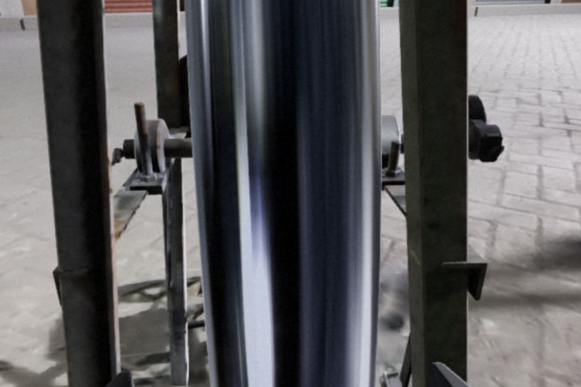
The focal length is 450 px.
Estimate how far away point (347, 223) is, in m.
0.10
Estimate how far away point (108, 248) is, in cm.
26.5
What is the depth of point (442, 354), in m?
0.27
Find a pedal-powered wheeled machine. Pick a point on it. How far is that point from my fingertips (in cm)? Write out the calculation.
Where the fingertips would meet: at (280, 381), depth ≈ 12.8 cm
Pedal-powered wheeled machine: at (271, 195), depth ≈ 10.5 cm
Ahead = object depth - fingertip depth = 10.5 - 12.8 = -2.3 cm
Right of the fingertips ≈ -0.3 cm
Down from the fingertips ≈ -5.3 cm
Straight-line distance = √(ahead² + right² + down²) = √((-2.3)² + (-0.3)² + (-5.3)²) = 5.8 cm
